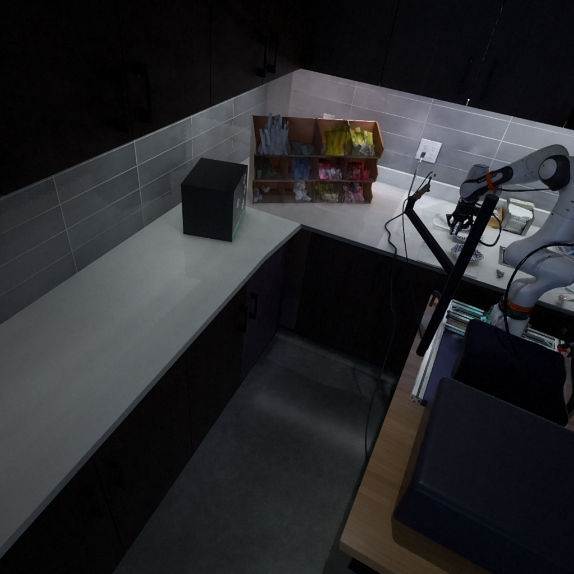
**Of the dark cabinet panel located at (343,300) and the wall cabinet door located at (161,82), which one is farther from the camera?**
The dark cabinet panel

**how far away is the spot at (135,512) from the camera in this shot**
Approx. 1.57 m

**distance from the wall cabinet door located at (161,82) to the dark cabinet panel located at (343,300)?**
Approx. 1.46 m

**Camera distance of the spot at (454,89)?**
Approx. 1.94 m

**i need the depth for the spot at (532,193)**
Approx. 2.34 m

